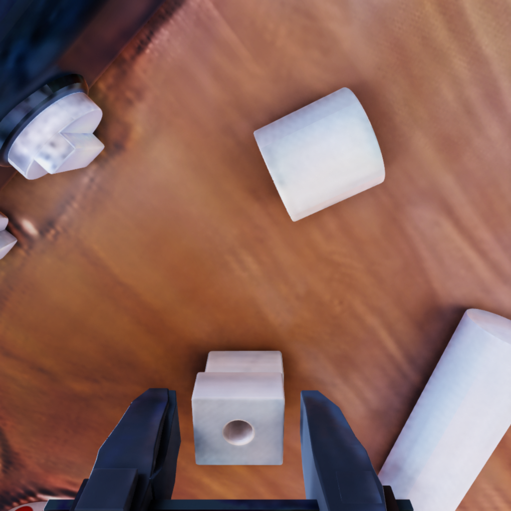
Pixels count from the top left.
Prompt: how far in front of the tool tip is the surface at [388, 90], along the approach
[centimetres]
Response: 2.0 cm

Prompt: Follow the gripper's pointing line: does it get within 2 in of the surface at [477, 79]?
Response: no

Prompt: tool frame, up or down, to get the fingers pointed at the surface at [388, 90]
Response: up

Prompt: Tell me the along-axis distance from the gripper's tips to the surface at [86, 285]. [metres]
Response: 0.020 m

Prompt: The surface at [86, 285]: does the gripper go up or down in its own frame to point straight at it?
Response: up

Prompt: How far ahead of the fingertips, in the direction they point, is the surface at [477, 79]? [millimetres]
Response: 20 mm

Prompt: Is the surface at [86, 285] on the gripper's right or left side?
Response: left

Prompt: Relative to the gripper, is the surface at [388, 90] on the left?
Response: no

